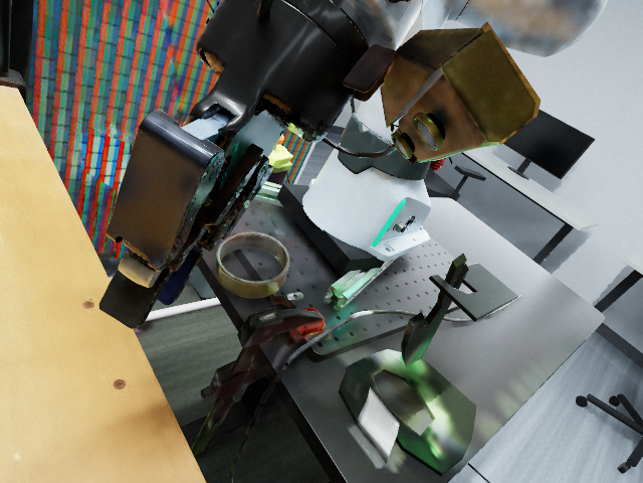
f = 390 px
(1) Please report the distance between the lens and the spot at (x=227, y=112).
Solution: 163 millimetres.
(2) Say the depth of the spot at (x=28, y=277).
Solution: 318 millimetres.
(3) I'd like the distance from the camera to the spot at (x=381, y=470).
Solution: 337 millimetres.
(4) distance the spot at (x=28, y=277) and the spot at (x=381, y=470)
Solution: 338 millimetres.
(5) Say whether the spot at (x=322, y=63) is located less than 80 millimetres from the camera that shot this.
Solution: No.
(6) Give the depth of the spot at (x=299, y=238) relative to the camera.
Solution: 562 millimetres.
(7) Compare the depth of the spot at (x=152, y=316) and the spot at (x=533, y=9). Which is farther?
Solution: The spot at (x=152, y=316).
